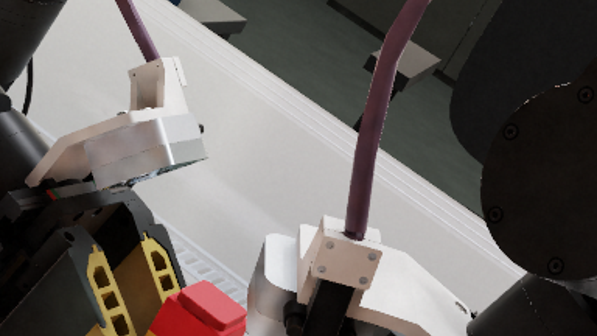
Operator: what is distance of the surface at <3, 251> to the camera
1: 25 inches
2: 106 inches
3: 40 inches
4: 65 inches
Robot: 1
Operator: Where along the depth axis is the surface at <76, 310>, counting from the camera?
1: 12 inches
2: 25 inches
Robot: 2
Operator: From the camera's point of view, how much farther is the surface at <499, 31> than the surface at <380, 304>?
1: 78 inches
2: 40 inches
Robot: 1
